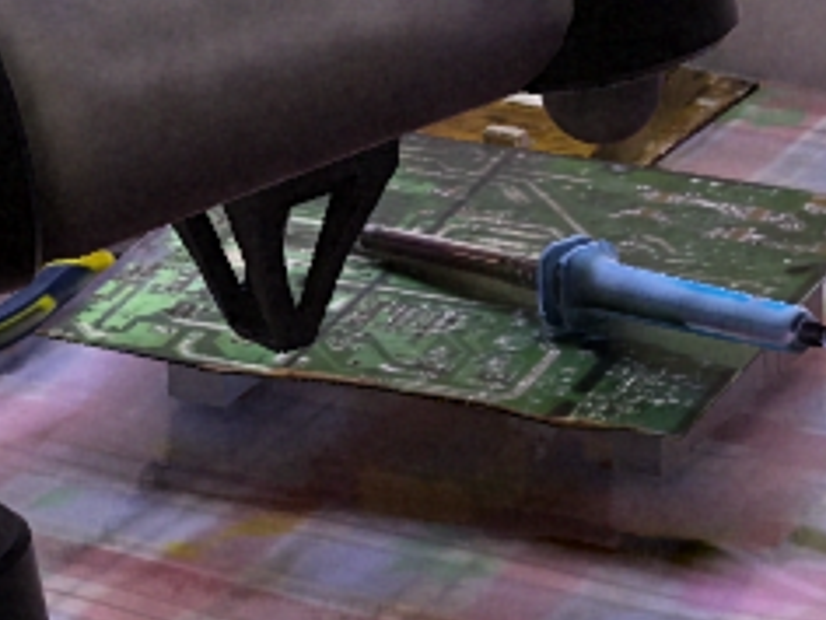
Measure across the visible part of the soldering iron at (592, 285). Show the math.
True span ~ 3.1 cm
Endpoints: (588, 325), (597, 241)
Span in the image = sqrt((597 - 588)**2 + (325 - 241)**2) = 84 px
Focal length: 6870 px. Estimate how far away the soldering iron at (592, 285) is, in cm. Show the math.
Distance from the camera = focal length * true span / span in the image = 6870 * 3.1 / 84 = 253.5 cm
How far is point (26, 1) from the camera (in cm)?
188.1
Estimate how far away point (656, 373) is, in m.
2.473
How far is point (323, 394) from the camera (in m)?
2.562
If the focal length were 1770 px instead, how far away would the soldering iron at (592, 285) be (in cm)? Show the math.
Distance from the camera = focal length * true span / span in the image = 1770 * 3.1 / 84 = 65.3 cm
